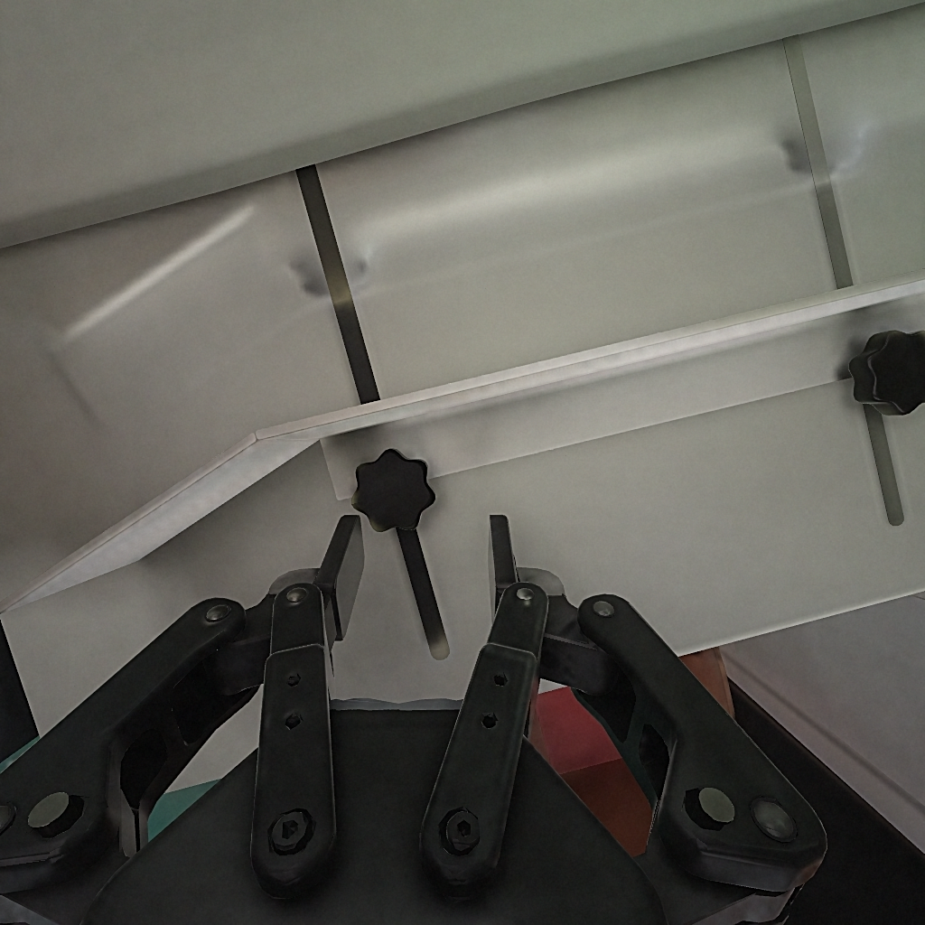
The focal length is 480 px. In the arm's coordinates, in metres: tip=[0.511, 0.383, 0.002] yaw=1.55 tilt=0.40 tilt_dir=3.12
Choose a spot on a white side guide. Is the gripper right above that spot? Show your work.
White side guide: pixel (509, 403)
Spot straight below the gripper: (431, 517)
Offset right in the image ≈ 0.032 m
Offset up in the image ≈ 0.048 m
Image right, in the arm's axes = (cos(yaw), sin(yaw)) = (cos(1.55), sin(1.55)) = (0.021, 1.000)
Image up, in the arm's axes = (-sin(yaw), cos(yaw)) = (-1.000, 0.021)
Move = offset right · image right + offset up · image up = 0.032 · (0.021, 1.000) + 0.048 · (-1.000, 0.021) = (-0.047, 0.033) m
Goal = tip + move = (0.511, 0.383) + (-0.047, 0.033) = (0.464, 0.416) m
Distance to move = √((-0.047)² + 0.033²) = 0.057 m
Lined up (within 0.02 m)? 0.057 ≥ 0.02, so no
